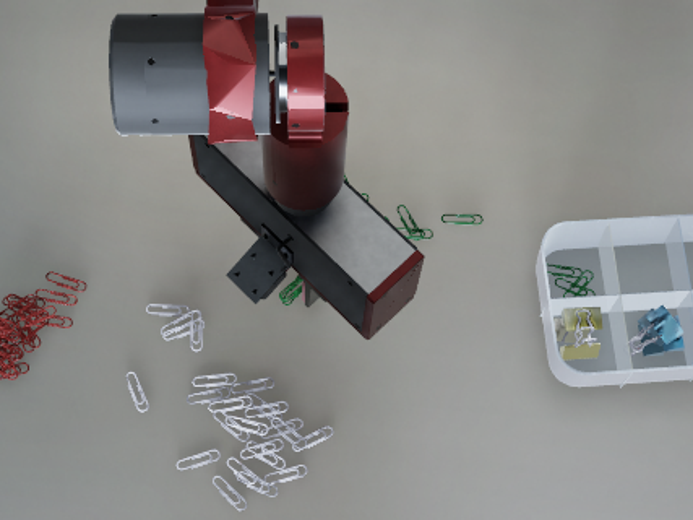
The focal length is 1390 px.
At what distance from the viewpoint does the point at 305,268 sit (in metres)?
0.86

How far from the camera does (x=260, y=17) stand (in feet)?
2.21

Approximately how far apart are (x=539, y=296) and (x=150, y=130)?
38.7 centimetres

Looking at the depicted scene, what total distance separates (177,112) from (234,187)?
189 millimetres

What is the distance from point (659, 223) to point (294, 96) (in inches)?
15.47

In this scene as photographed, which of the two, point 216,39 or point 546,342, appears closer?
point 216,39

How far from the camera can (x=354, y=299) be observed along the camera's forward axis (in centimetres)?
82.4

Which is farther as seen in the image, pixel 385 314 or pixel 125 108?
pixel 385 314

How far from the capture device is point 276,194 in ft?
2.58

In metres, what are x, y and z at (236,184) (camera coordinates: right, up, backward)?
(-0.067, 0.046, -0.847)

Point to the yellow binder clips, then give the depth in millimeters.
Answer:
(580, 353), 954 millimeters

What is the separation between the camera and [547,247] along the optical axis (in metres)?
0.98

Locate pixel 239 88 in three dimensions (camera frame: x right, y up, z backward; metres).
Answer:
(-0.051, 0.081, -0.660)

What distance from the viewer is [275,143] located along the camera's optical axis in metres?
0.73

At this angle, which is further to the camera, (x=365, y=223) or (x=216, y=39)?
(x=365, y=223)

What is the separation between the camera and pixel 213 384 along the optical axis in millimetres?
947

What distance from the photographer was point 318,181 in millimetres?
761

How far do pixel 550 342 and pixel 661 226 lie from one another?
0.392ft

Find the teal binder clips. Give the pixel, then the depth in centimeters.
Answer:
(667,324), 94.7 centimeters
